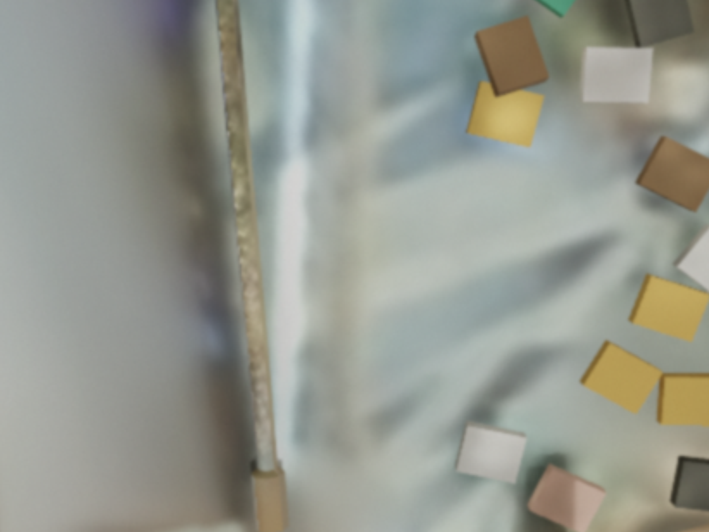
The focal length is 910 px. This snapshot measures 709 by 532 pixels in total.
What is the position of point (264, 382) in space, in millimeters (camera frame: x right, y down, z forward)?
(-15, 20, 155)

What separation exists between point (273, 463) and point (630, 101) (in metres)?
0.09

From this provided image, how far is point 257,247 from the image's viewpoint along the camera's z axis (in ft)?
0.50

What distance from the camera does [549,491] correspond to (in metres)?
0.16

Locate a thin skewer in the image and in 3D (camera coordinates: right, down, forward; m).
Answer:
(259, 372), at (-0.016, 0.018, 0.155)

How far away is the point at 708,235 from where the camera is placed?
0.505 ft

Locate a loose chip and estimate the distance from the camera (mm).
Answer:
(694, 401), 159 mm

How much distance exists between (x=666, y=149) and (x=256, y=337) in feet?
0.25

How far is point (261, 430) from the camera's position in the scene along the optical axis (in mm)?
156

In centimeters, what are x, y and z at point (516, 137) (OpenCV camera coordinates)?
(2.7, -2.1, 15.2)

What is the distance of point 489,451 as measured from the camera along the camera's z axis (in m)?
0.16

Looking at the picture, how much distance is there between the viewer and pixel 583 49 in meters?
0.15

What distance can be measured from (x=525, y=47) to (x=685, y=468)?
7.8 centimetres

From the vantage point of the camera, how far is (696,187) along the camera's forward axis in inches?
6.01

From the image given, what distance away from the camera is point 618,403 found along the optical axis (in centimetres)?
15.9
